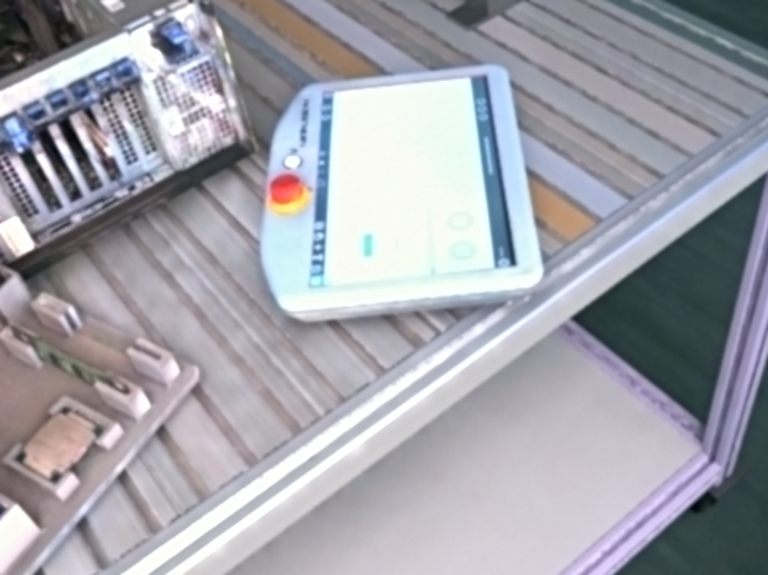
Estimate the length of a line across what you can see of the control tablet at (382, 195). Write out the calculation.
Physical size ≈ 22.9 cm
Opposite edges: (264, 208), (526, 180)
Size in the image = √((526 − 264)² + (208 − 180)²) = 263 px
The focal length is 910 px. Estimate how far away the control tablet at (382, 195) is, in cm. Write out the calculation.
Distance = focal length × physical size ÷ size in the image = 910 × 22.9 ÷ 263 = 79.2 cm
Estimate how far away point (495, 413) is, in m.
1.47
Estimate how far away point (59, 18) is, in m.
0.91
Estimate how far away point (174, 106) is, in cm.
83.0
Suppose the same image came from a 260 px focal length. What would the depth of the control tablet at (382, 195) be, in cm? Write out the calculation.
Distance = focal length × physical size ÷ size in the image = 260 × 22.9 ÷ 263 = 22.6 cm
